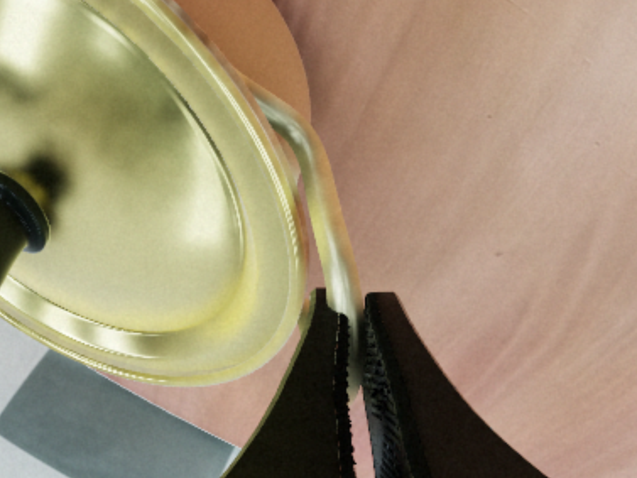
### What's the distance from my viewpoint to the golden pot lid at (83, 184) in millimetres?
133 millimeters.

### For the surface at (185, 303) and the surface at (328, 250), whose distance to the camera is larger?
The surface at (185, 303).

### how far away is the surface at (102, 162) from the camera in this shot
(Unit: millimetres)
127 millimeters.

